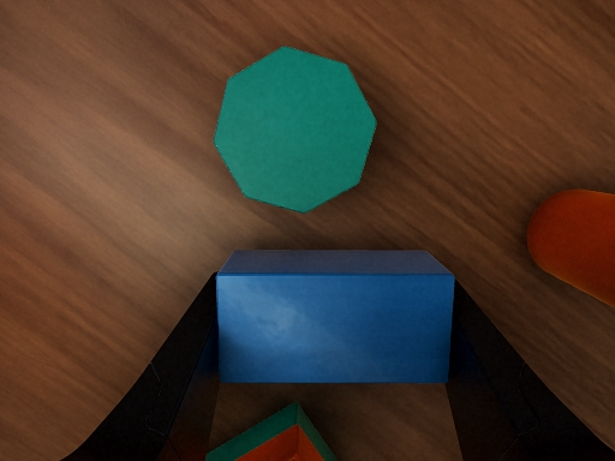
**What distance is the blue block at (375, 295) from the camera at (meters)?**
0.116 m

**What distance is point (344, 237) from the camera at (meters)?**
0.152 m

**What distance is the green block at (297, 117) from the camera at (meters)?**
0.105 m

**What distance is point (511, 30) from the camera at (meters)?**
0.141 m

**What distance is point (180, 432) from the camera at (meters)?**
0.099 m

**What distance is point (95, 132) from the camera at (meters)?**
0.146 m

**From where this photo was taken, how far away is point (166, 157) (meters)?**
0.148 m

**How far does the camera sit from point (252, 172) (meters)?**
0.107 m

